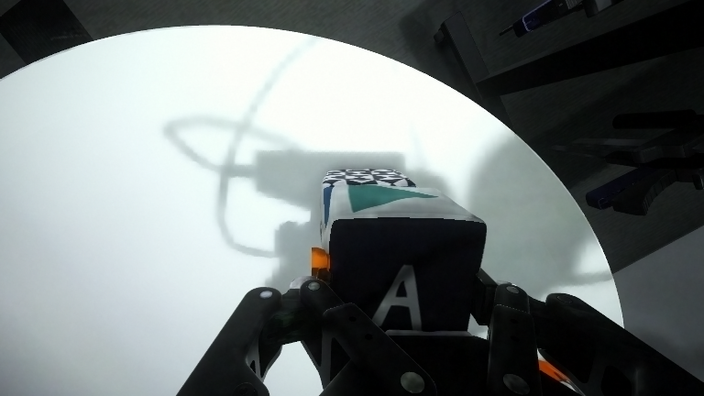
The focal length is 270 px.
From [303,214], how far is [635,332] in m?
1.28

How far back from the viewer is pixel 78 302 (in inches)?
12.64

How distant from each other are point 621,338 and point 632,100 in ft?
4.51

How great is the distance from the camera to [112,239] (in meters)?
0.30

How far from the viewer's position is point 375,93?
27.6cm

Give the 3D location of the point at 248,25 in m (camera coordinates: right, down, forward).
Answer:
(-0.345, -0.578, 0.911)

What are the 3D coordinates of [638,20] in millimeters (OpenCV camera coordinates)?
(405, -251, 385)

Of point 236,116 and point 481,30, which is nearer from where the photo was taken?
point 236,116

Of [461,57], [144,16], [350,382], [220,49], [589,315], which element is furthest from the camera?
[144,16]

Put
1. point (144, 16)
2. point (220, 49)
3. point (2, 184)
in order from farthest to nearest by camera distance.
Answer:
point (144, 16) → point (2, 184) → point (220, 49)

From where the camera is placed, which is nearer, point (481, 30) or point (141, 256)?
point (141, 256)

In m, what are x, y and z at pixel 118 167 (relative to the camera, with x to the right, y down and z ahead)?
(-0.245, -0.032, 0.287)

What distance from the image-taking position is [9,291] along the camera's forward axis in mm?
316

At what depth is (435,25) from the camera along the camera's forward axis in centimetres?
92.8

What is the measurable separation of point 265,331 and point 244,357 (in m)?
0.03

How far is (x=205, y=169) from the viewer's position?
289 mm

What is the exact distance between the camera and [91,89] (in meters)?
0.27

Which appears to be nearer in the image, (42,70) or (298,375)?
(42,70)

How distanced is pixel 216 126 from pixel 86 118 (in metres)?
0.13

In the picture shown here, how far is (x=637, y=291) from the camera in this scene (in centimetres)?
104.1

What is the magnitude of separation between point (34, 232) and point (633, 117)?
2.556 ft

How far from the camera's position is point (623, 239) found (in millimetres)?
1127

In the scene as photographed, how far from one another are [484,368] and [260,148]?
0.27 metres
